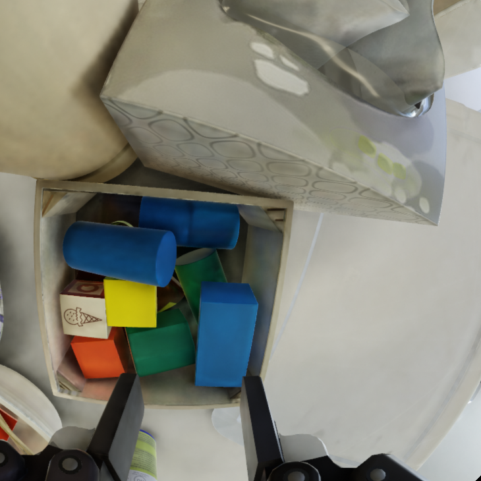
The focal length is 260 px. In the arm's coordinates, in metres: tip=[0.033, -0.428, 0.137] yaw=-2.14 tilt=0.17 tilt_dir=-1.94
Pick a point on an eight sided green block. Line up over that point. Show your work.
Eight sided green block: pixel (147, 343)
Where the gripper would land: (176, 303)
Gap right in the picture ≈ -0.019 m
Gap up in the picture ≈ -0.013 m
Picture right, in the arm's axes = (cos(yaw), sin(yaw)) = (cos(-2.14), sin(-2.14)) = (-0.539, -0.842)
Picture up, in the arm's axes = (-sin(yaw), cos(yaw)) = (0.842, -0.539)
Move = gap right × picture right + gap up × picture up = -0.019 × (-0.539, -0.842) + (-0.013) × (0.842, -0.539) = (-0.001, 0.023) m
Goal = tip + move = (0.033, -0.428) + (-0.001, 0.023) = (0.032, -0.405) m
Distance to move = √((-0.001)² + 0.023²) = 0.023 m
Lined up to begin with (within 0.02 m)? 0.023 ≥ 0.02, so no
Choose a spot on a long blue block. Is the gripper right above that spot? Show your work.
Long blue block: pixel (221, 360)
Where the gripper would land: (176, 303)
Gap right in the picture ≈ 0.021 m
Gap up in the picture ≈ -0.018 m
Picture right, in the arm's axes = (cos(yaw), sin(yaw)) = (cos(-2.14), sin(-2.14)) = (-0.539, -0.842)
Picture up, in the arm's axes = (-sin(yaw), cos(yaw)) = (0.842, -0.539)
Move = gap right × picture right + gap up × picture up = 0.021 × (-0.539, -0.842) + (-0.018) × (0.842, -0.539) = (-0.026, -0.008) m
Goal = tip + move = (0.033, -0.428) + (-0.026, -0.008) = (0.007, -0.436) m
Distance to move = √((-0.026)² + (-0.008)²) = 0.027 m
Lined up (within 0.02 m)? 0.027 ≥ 0.02, so no
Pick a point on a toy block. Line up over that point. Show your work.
Toy block: pixel (79, 317)
Where the gripper would land: (176, 303)
Gap right in the picture ≈ -0.060 m
Gap up in the picture ≈ 0.002 m
Picture right, in the arm's axes = (cos(yaw), sin(yaw)) = (cos(-2.14), sin(-2.14)) = (-0.539, -0.842)
Picture up, in the arm's axes = (-sin(yaw), cos(yaw)) = (0.842, -0.539)
Move = gap right × picture right + gap up × picture up = -0.060 × (-0.539, -0.842) + 0.002 × (0.842, -0.539) = (0.034, 0.049) m
Goal = tip + move = (0.033, -0.428) + (0.034, 0.049) = (0.067, -0.379) m
Distance to move = √(0.034² + 0.049²) = 0.060 m
Lined up to begin with (within 0.02 m)? 0.060 ≥ 0.02, so no
